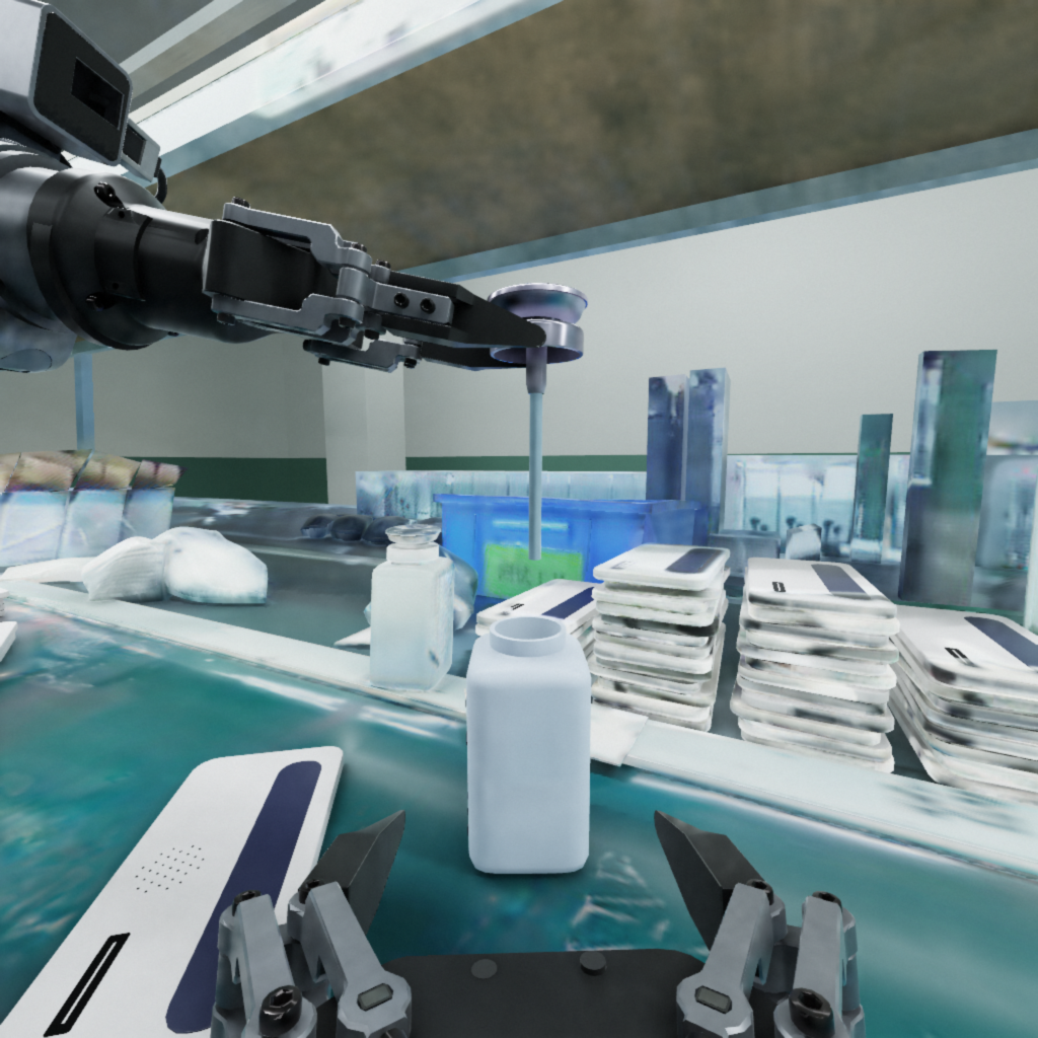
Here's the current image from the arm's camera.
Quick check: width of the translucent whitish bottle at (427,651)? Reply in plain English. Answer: Edge to edge, the translucent whitish bottle at (427,651) spans 6.4 centimeters.
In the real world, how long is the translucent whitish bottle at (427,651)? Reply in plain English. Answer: Based on the photo, the length of the translucent whitish bottle at (427,651) is estimated at 9.4 centimeters.
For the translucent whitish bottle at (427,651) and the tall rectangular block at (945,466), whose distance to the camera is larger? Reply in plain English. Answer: Comparing the tall rectangular block at (945,466) and the translucent whitish bottle at (427,651), the more distant object is the tall rectangular block.
